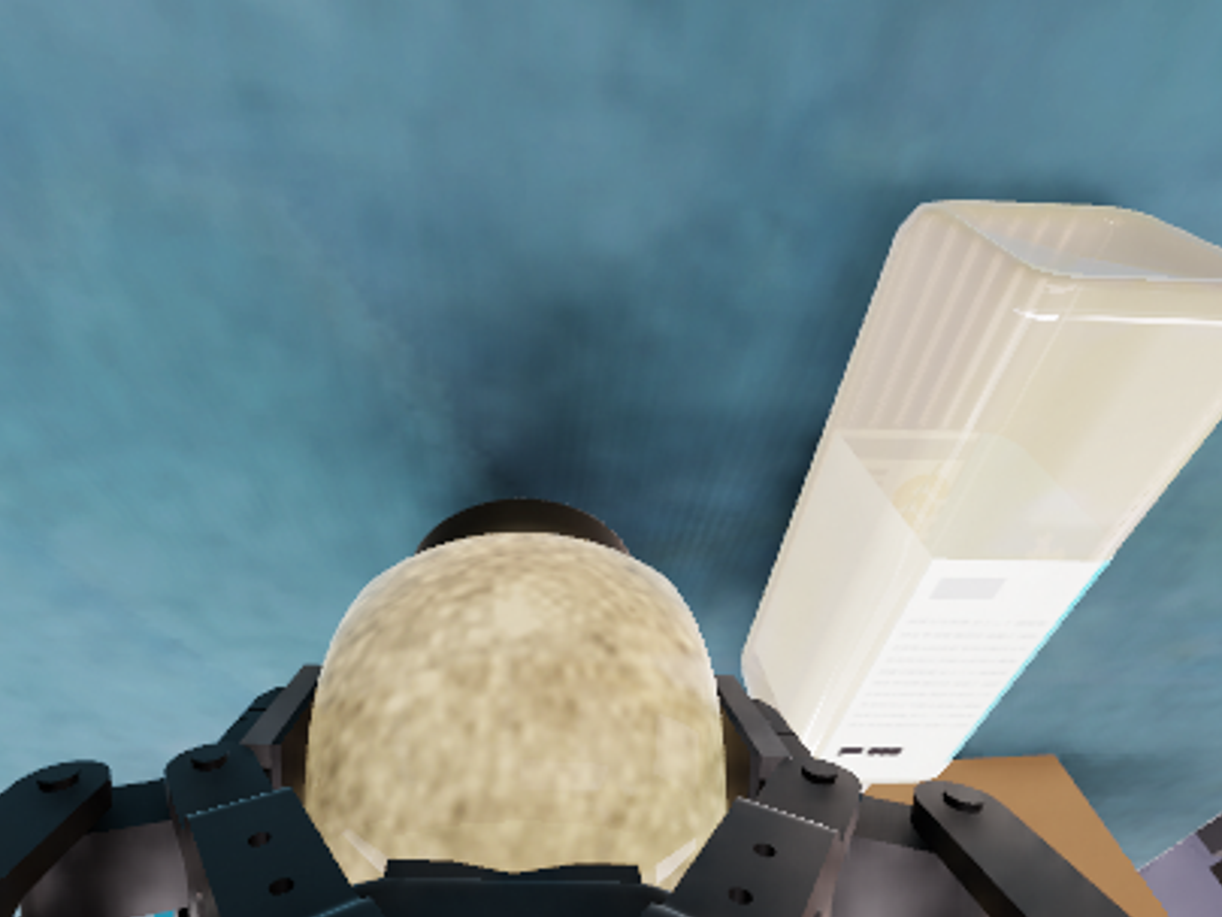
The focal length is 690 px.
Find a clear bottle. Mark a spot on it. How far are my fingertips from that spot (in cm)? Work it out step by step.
Where the fingertips would meet: at (519, 708), depth: about 15.2 cm
Clear bottle: at (1035, 382), depth: about 13.0 cm
Forward = object depth - fingertip depth = 13.0 - 15.2 = -2.2 cm
Right of the fingertips: about 9.7 cm
Down from the fingertips: about -6.6 cm
Distance = sqrt(forward^2 + right^2 + down^2) = sqrt((-2.2)^2 + 9.7^2 + (-6.6)^2) = 11.9 cm
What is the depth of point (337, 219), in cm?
16.1
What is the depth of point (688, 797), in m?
0.112
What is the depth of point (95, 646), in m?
0.257
